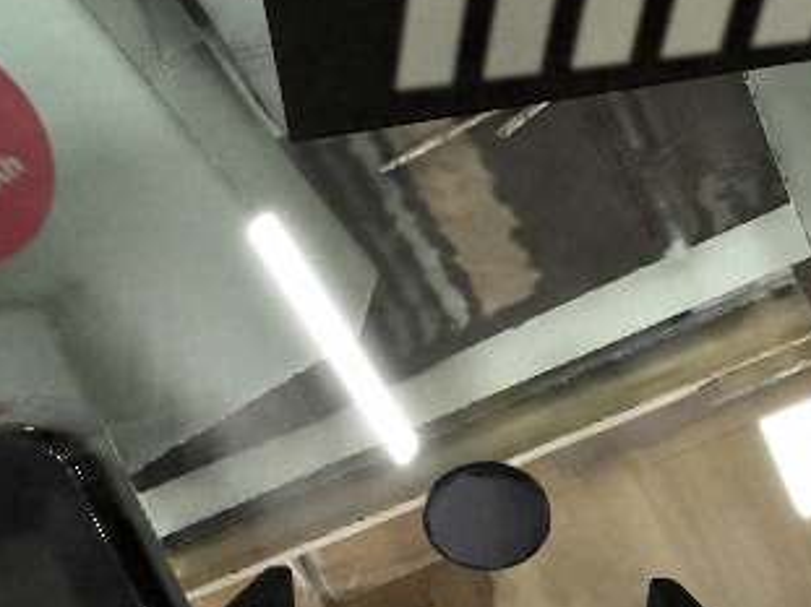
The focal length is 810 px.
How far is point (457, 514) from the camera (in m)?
0.12
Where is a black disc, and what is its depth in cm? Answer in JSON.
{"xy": [499, 511], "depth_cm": 12.5}
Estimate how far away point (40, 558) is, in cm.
12.1
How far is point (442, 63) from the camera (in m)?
0.08
